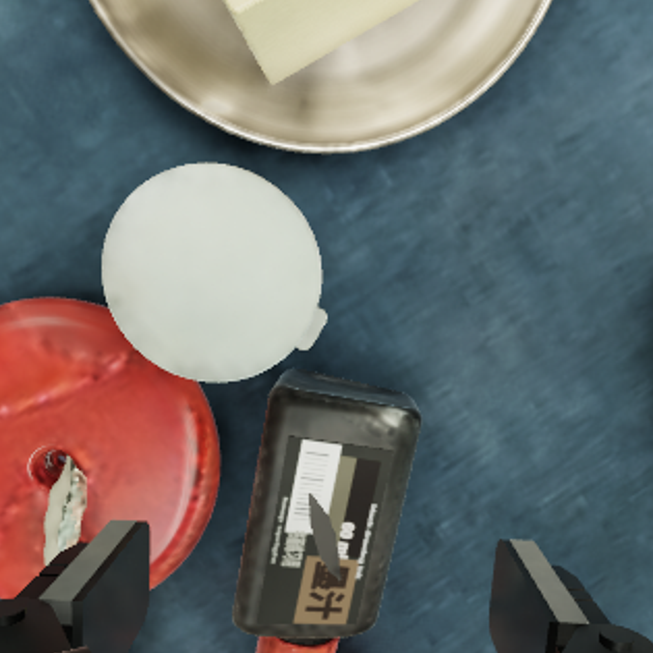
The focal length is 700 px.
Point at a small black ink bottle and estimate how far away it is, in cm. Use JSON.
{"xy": [347, 481], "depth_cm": 20.0}
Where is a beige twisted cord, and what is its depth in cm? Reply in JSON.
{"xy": [54, 517], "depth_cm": 20.1}
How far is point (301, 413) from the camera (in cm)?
19.4
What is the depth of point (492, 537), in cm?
24.1
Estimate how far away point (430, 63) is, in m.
0.205
